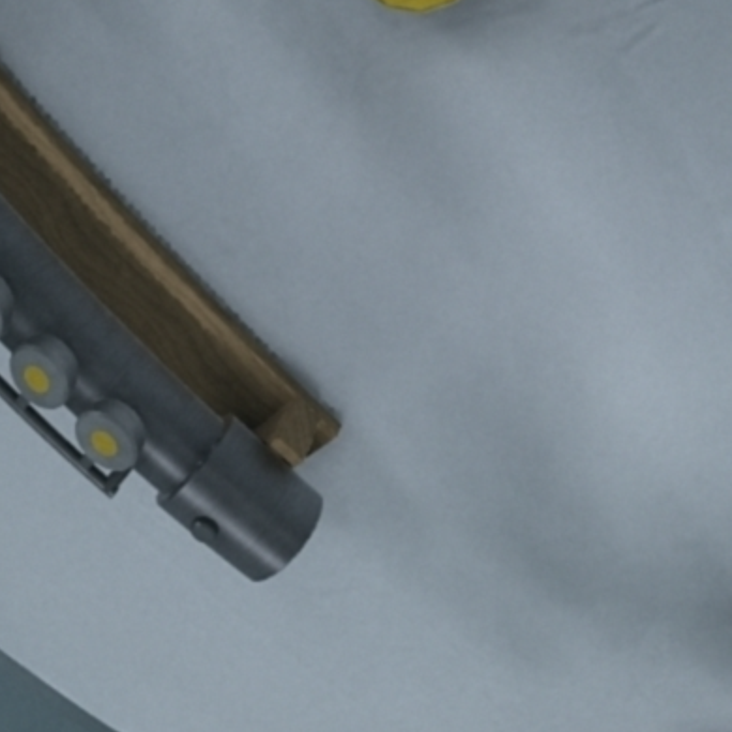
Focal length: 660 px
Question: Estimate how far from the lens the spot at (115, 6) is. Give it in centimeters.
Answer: It's 17.6 cm away.

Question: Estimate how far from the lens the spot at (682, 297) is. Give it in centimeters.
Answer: It's 19.0 cm away.

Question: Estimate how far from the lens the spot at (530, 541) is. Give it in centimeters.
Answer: It's 25.3 cm away.

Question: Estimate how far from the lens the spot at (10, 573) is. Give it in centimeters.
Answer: It's 34.0 cm away.

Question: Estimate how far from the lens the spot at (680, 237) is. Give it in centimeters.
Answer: It's 18.0 cm away.

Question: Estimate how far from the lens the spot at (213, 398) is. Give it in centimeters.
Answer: It's 23.4 cm away.

